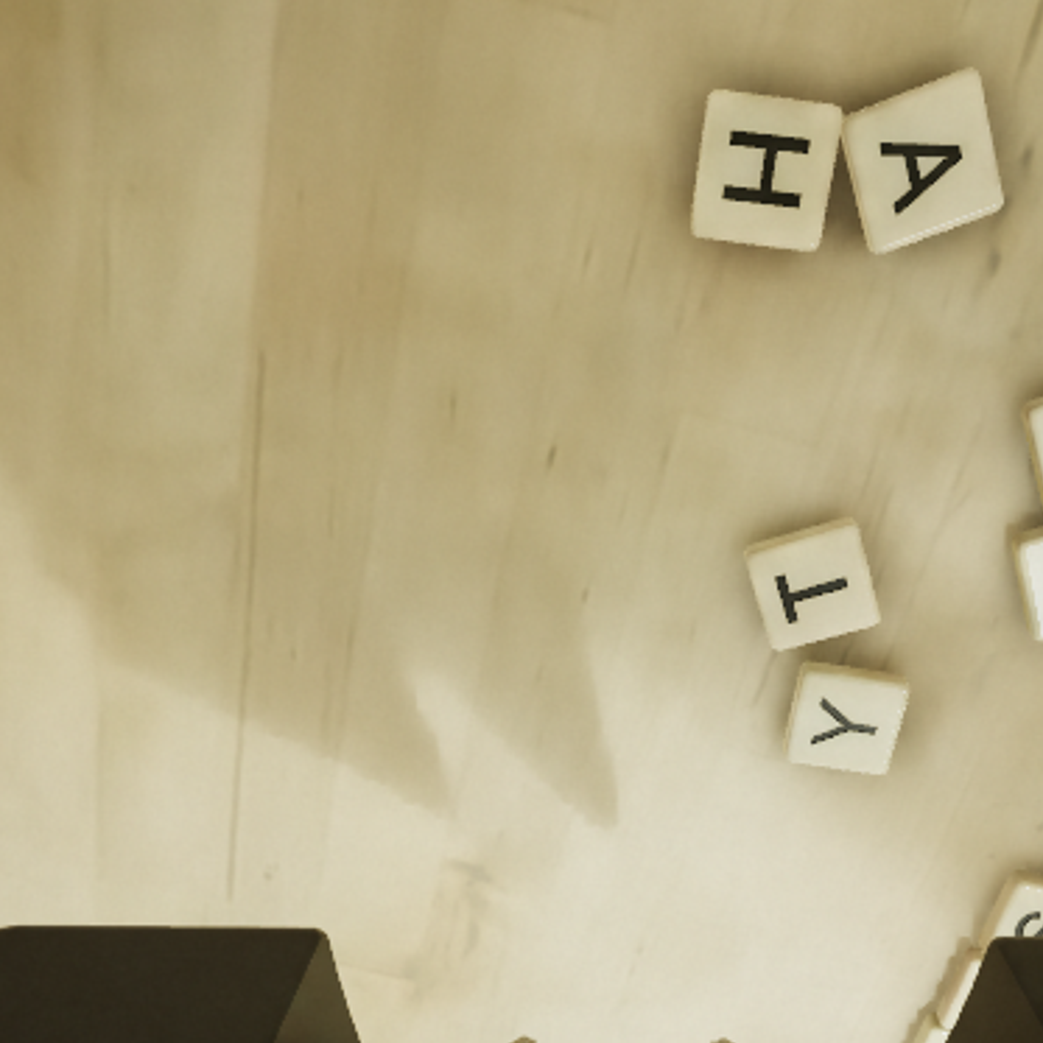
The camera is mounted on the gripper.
Q1. How wide is the letter tile located at (926, 135), for grasping purposes? I need it in centimetres.
A1. 1.9cm

Q2. Give me the depth of the letter tile located at (926, 135). I need it in centimetres.
A2. 13.4cm

